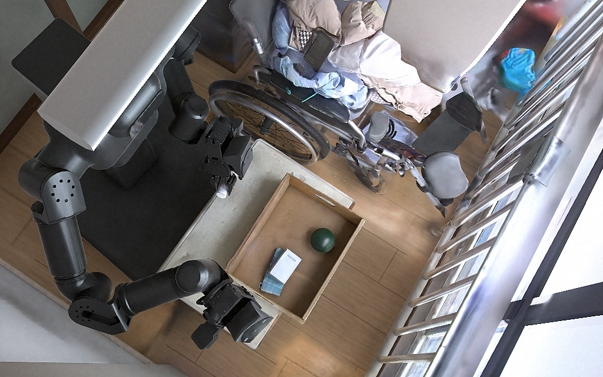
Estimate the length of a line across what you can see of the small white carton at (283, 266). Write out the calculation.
Actual size ≈ 9.5 cm
Endpoints: (275, 279), (294, 253)
Size in pixels = sqrt((294 - 275)^2 + (279 - 253)^2) = 32 px
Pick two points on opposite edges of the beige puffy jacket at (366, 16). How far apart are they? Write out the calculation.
Actual size ≈ 13.4 cm
Endpoints: (340, 27), (383, 10)
Size in pixels = sqrt((383 - 340)^2 + (27 - 10)^2) = 46 px
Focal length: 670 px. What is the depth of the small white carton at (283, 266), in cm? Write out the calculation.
Depth = focal length * actual size / size in pixels = 670 * 9.5 / 32 = 198.9 cm
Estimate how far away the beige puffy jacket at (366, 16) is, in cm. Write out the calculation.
Depth = focal length * actual size / size in pixels = 670 * 13.4 / 46 = 195.2 cm
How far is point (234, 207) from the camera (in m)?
2.065
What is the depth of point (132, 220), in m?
2.247
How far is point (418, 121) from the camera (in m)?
2.265
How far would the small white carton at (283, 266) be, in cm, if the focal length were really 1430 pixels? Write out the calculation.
Depth = focal length * actual size / size in pixels = 1430 * 9.5 / 32 = 424.5 cm
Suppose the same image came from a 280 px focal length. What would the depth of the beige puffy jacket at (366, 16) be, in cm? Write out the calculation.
Depth = focal length * actual size / size in pixels = 280 * 13.4 / 46 = 81.6 cm
